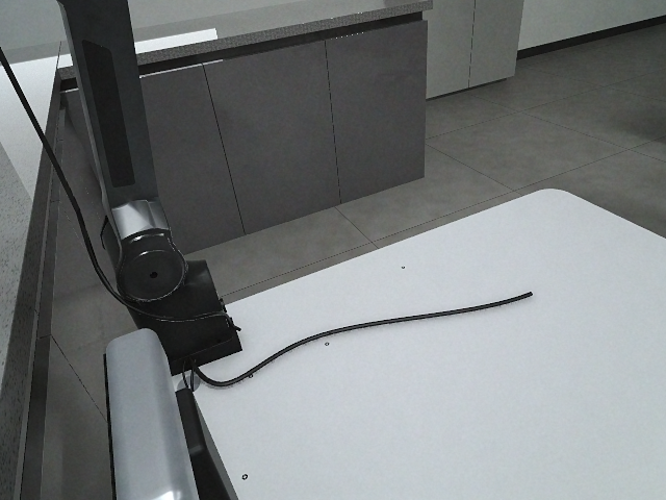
**Question:** How far away from the viewer does the spot at column 607, row 342 sit?
(A) 91 cm (B) 49 cm (C) 170 cm
**Answer:** (B) 49 cm

**Question:** Between the spot at column 184, row 457 and the spot at column 230, row 39, what's the distance?
(A) 118 cm (B) 80 cm (C) 175 cm (D) 54 cm
**Answer:** (C) 175 cm

**Question:** Estimate the distance between the camera and the spot at column 537, row 239.
(A) 24 cm (B) 106 cm (C) 65 cm (D) 40 cm
**Answer:** (C) 65 cm

**Question:** I'd like the distance from the camera to the spot at column 265, row 38.
(A) 37 cm (B) 171 cm (C) 79 cm
**Answer:** (B) 171 cm

**Question:** how far away is the spot at column 436, row 406 from the camera in this shot
(A) 44 cm (B) 21 cm (C) 31 cm
**Answer:** (A) 44 cm

**Question:** In three-dimensional space, how far apart are the spot at column 436, row 406 and the spot at column 552, row 197?
(A) 30 cm (B) 46 cm
**Answer:** (B) 46 cm

**Question:** Which lies at a shorter distance from the camera: the spot at column 184, row 457 or the spot at column 552, row 197?
(A) the spot at column 184, row 457 (B) the spot at column 552, row 197
**Answer:** (A) the spot at column 184, row 457

**Question:** Let me know the depth of the spot at column 230, row 39.
(A) 101 cm (B) 166 cm (C) 61 cm (D) 37 cm
**Answer:** (B) 166 cm

